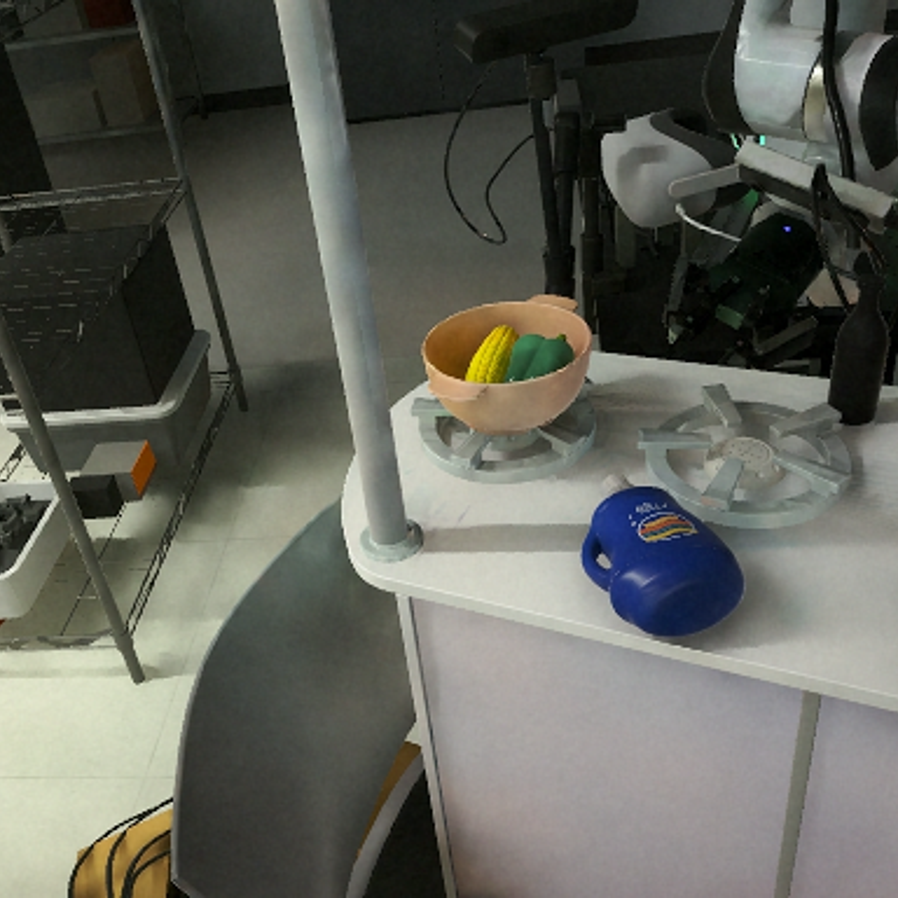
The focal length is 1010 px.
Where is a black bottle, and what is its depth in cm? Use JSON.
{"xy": [859, 358], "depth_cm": 68.0}
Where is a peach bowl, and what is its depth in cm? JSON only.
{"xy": [489, 408], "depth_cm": 68.1}
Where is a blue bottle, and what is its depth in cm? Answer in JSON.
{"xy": [669, 583], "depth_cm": 54.8}
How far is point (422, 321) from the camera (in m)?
2.85
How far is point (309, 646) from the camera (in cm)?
83.2
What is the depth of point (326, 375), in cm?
267.5
